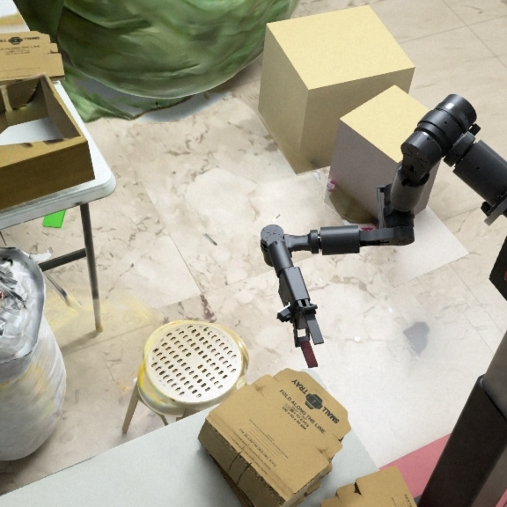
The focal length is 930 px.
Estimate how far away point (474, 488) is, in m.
2.458
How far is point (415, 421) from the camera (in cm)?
306.8
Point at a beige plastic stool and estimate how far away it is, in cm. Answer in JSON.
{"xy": [194, 403], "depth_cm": 250.8}
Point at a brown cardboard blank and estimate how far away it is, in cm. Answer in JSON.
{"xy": [292, 437], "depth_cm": 197.0}
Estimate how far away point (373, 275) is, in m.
3.439
